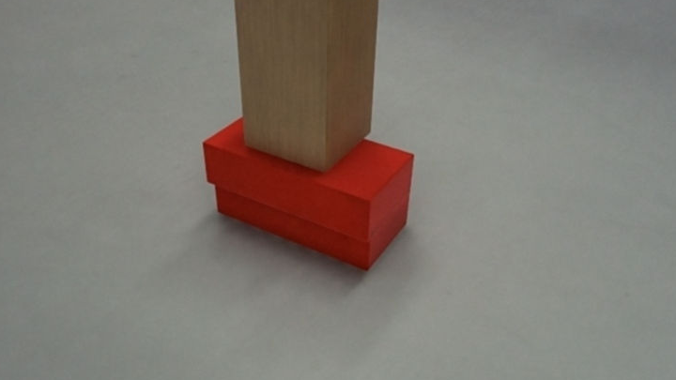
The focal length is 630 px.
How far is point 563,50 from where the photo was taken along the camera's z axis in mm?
302

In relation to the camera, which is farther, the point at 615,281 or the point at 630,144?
the point at 630,144

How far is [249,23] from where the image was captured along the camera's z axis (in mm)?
147

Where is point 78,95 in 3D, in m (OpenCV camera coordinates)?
(-0.100, -0.036, 0.249)

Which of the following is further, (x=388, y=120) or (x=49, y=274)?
(x=388, y=120)

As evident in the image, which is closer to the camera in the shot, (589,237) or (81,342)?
(81,342)

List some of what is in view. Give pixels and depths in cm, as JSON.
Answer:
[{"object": "tan wood block", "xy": [324, 112], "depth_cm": 14.8}, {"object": "red block", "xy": [344, 206], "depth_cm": 15.4}]

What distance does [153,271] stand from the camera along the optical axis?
6.56 inches

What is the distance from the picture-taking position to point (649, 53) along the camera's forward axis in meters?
0.303

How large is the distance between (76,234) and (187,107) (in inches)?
3.11

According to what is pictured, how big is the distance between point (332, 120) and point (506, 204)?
2.85 inches

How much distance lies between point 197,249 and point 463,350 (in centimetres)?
7.7

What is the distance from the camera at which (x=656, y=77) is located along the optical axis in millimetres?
279

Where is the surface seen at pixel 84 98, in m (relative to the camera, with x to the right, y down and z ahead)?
(-0.097, -0.035, 0.247)

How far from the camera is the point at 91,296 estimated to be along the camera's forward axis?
6.25 inches

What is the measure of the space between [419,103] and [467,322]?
11.8 centimetres

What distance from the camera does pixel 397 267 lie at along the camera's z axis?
17.0 centimetres

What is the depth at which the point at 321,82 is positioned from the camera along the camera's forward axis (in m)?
0.145
